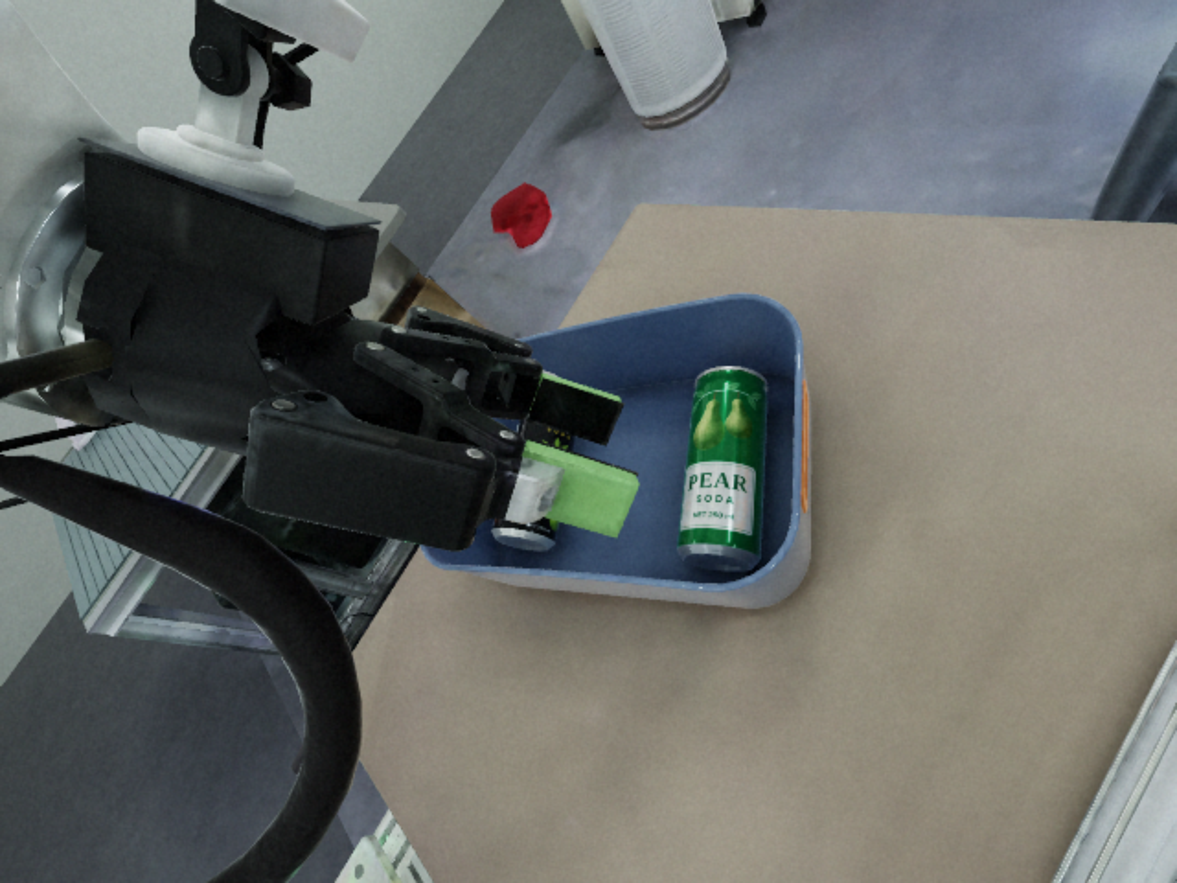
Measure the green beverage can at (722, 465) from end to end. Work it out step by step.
Real span ≈ 13.8 cm
Endpoints: (717, 569), (728, 366)
Span in the image = √((728 − 717)² + (569 − 366)²) = 203 px
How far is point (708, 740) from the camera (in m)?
0.324
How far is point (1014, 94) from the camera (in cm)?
143.0
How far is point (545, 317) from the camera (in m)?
2.040
